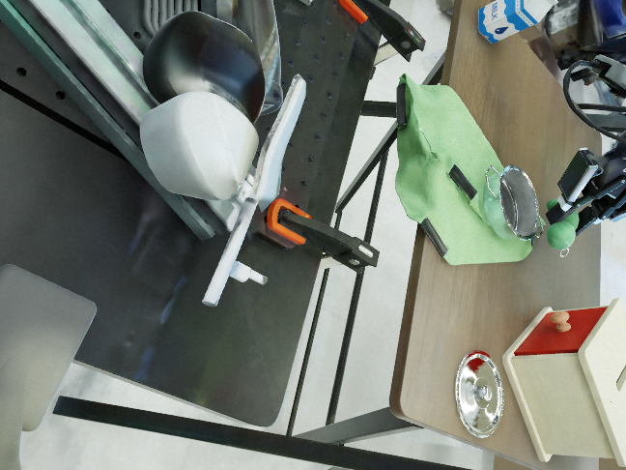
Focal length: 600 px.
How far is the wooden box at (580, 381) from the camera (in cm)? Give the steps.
Actual size ≈ 17.9 cm
Edge pixels: (555, 310), (607, 458)
Apparent size = sqrt((607 - 555)^2 + (458 - 310)^2) = 157 px
Distance from the camera = focal length * actual size / apparent size = 600 * 17.9 / 157 = 68.4 cm
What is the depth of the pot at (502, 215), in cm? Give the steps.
Actual size ≈ 8.8 cm
Edge pixels: (504, 169), (517, 237)
Apparent size = sqrt((517 - 504)^2 + (237 - 169)^2) = 69 px
Distance from the camera = focal length * actual size / apparent size = 600 * 8.8 / 69 = 76.5 cm
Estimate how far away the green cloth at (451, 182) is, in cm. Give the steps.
Actual size ≈ 26.6 cm
Edge pixels: (399, 78), (491, 262)
Apparent size = sqrt((491 - 399)^2 + (262 - 78)^2) = 206 px
Distance from the camera = focal length * actual size / apparent size = 600 * 26.6 / 206 = 77.5 cm
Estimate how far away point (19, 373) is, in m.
0.332
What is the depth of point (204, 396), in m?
0.440
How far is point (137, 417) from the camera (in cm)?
98.1
